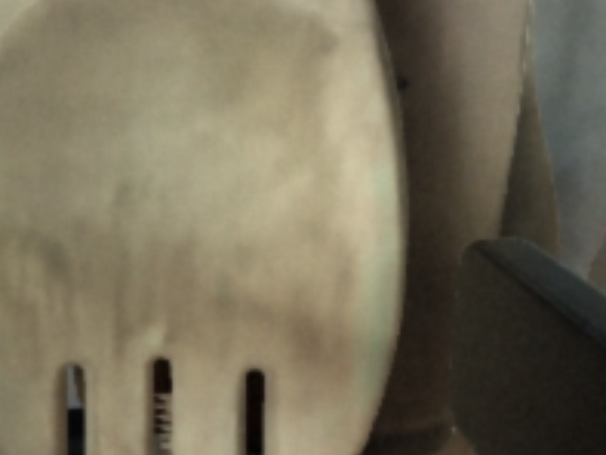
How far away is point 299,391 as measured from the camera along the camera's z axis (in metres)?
0.11

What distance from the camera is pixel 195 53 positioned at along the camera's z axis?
0.10 metres

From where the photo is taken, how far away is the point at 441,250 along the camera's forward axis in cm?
11.7

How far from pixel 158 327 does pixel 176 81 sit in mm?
33

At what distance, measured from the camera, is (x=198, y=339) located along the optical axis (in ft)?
0.37

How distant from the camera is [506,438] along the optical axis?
8.7cm

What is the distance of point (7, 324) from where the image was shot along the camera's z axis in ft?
0.35

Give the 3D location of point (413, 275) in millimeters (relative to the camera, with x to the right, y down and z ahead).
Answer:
(14, 6, 118)

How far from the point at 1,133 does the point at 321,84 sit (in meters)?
0.04

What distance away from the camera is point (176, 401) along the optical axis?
0.12 meters

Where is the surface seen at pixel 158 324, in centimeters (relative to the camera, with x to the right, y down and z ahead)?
(-2.0, 1.3, 11.1)

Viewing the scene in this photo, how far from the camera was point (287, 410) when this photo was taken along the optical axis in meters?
0.12

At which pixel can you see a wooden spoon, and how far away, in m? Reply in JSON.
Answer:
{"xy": [161, 133], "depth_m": 0.104}
